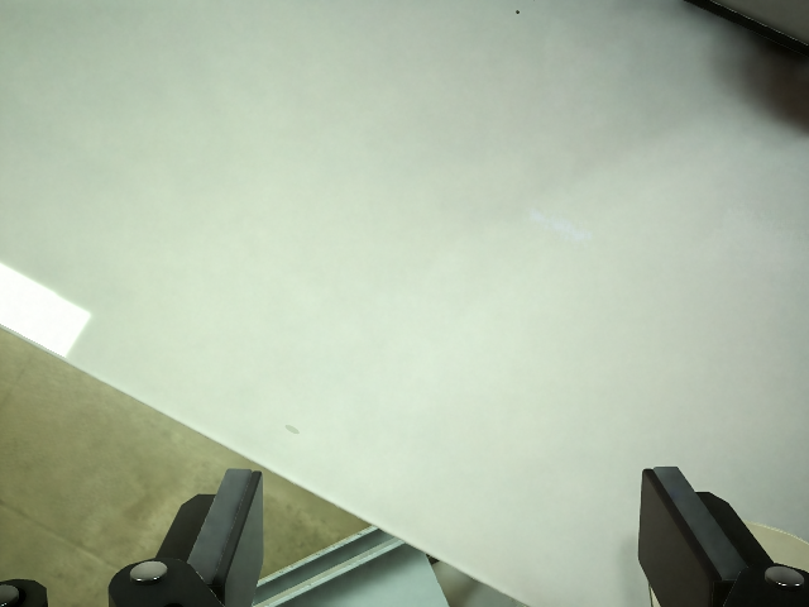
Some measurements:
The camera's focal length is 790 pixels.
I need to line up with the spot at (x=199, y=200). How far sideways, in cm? 9.4 left
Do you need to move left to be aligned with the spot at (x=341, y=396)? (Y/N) Y
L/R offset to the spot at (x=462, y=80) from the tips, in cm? 1.6 right
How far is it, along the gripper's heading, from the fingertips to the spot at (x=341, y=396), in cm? 14.2
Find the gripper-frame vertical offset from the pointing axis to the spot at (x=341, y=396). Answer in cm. 3.0 down
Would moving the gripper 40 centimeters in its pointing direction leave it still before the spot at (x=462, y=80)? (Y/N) N
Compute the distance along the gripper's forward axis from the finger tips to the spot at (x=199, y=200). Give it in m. 0.174
